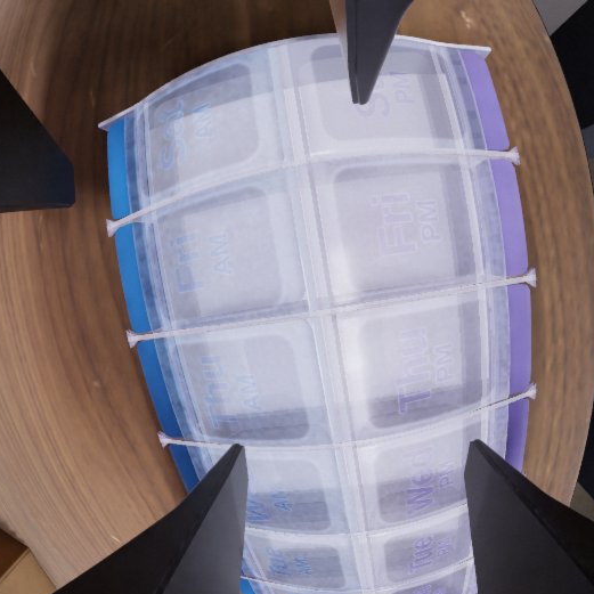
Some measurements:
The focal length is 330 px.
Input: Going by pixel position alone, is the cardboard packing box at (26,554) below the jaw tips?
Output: Yes.
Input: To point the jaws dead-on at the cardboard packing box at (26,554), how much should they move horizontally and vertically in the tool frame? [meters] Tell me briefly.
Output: You'd go 0.24 m left and 0.15 m down.
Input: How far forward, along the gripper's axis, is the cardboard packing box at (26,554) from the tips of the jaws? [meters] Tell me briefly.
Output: 0.03 m in the pointing direction.
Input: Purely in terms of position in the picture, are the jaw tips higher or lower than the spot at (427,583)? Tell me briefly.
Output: In the picture, the jaw tips appear higher than the spot at (427,583).
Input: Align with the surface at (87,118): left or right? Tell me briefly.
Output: Looks like left.
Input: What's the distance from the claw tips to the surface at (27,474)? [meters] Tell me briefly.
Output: The surface at (27,474) is 0.19 m away.
